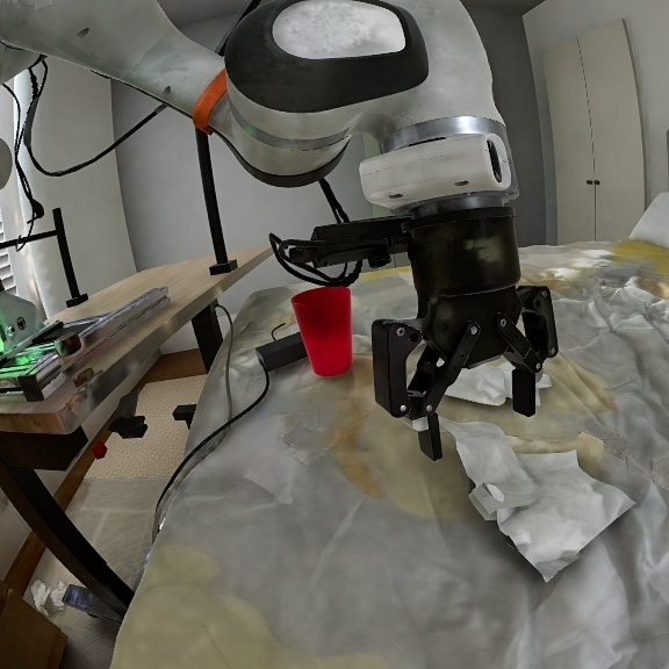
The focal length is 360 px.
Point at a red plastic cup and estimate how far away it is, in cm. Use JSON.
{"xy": [331, 329], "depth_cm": 43.4}
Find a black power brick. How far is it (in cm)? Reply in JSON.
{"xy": [295, 350], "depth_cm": 52.6}
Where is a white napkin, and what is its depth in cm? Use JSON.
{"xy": [560, 506], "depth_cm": 21.8}
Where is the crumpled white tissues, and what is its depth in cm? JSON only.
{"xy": [59, 591], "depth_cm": 61.3}
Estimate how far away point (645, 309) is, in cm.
58.7
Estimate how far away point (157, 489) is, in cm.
115.7
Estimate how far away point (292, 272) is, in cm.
31.9
